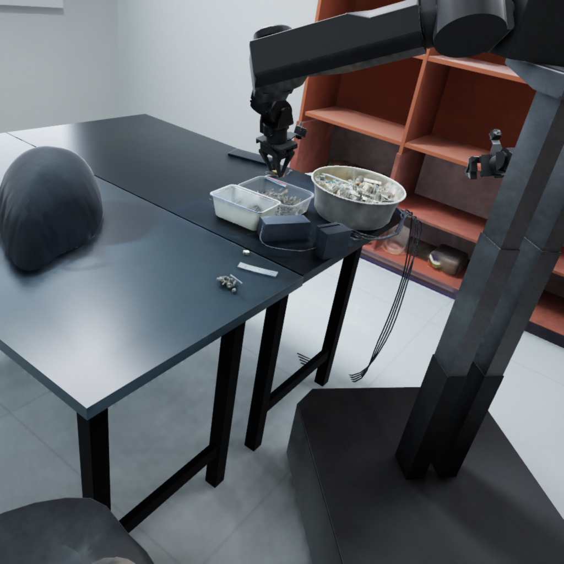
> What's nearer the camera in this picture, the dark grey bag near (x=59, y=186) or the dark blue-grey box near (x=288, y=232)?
Looks like the dark grey bag.
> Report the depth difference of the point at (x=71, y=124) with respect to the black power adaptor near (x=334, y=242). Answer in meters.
0.63 m farther.
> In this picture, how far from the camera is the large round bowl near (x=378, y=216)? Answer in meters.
I'd say 1.45 m.
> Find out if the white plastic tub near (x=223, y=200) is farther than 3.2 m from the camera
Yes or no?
no
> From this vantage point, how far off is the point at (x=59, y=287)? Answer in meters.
The depth is 1.03 m.
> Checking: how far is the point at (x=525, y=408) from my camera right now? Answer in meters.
2.05 m, roughly.
